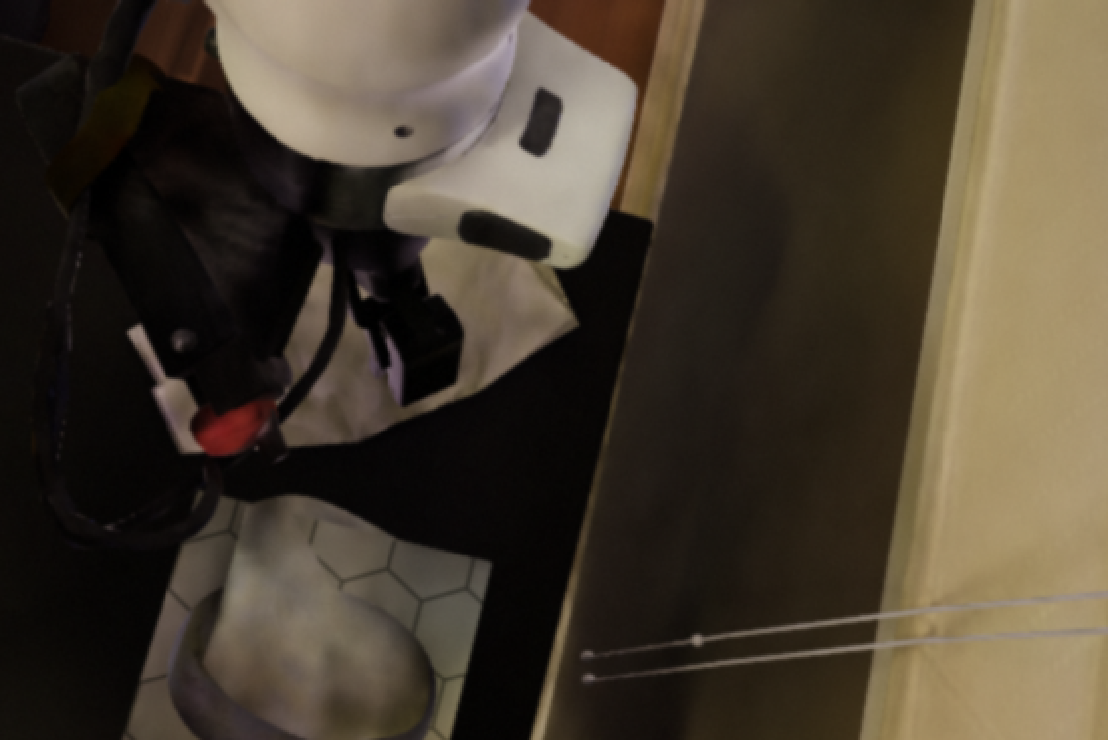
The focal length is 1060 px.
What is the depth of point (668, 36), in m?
1.296
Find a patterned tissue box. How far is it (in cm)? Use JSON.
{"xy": [252, 655], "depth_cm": 36.0}
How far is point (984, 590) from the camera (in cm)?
33.1
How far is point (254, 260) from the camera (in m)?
0.341
